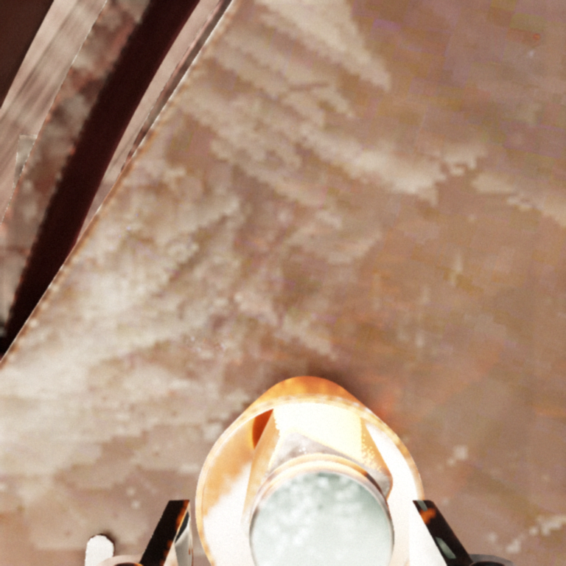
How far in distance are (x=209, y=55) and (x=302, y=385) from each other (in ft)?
0.539

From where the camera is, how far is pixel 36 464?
26.8cm

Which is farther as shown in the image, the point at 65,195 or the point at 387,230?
the point at 65,195

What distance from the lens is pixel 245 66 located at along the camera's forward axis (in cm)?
25.8

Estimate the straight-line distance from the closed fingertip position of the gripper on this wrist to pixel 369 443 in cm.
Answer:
4.9

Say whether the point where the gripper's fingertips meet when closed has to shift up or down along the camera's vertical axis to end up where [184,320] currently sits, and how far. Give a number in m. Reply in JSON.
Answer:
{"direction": "up", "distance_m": 0.055}

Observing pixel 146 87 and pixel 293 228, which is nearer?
pixel 293 228

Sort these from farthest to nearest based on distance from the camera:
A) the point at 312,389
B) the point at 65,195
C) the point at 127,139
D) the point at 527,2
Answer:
the point at 127,139, the point at 65,195, the point at 527,2, the point at 312,389

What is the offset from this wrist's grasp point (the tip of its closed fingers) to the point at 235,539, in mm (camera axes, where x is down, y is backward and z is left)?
(21, -32, 23)

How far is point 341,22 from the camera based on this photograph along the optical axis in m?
0.256

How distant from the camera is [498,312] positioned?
0.258 meters

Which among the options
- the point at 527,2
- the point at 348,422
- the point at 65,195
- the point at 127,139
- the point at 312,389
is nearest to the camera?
the point at 312,389

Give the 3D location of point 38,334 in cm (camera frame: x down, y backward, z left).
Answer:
(2.5, -26.6, 12.2)

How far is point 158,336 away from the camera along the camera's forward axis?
26.4cm

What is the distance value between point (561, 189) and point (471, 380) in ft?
0.330

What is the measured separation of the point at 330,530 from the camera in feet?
0.507

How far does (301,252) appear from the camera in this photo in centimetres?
26.0

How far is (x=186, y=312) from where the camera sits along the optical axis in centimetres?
26.3

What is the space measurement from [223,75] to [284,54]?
3.1 centimetres

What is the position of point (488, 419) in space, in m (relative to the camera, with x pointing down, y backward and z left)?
(0.066, -0.259, -0.100)

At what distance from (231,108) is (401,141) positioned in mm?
83

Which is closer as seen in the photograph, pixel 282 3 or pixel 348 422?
pixel 348 422

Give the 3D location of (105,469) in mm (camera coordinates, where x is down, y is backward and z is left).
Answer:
(93, -267, 89)

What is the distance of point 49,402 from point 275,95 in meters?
0.188

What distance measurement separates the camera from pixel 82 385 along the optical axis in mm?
266

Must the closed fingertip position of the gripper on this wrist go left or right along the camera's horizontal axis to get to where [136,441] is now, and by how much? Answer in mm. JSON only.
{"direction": "left", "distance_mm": 78}

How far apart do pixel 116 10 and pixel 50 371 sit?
200 mm
